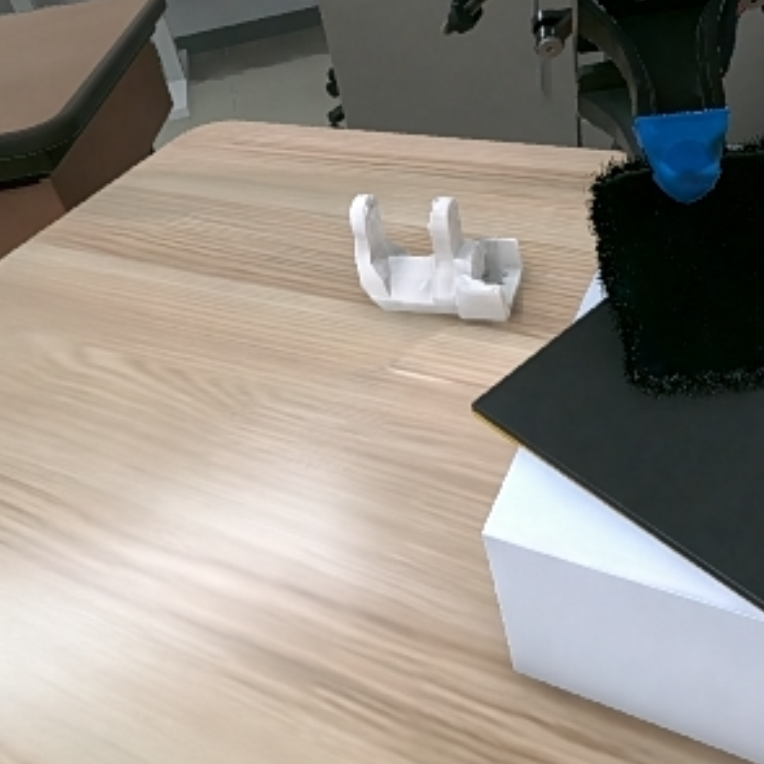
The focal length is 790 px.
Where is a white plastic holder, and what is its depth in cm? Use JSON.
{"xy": [495, 268], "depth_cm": 44.5}
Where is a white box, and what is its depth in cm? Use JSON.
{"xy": [651, 630], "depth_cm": 21.2}
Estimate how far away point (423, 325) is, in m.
0.424
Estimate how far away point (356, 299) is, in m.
0.451
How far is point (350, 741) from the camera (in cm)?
25.6
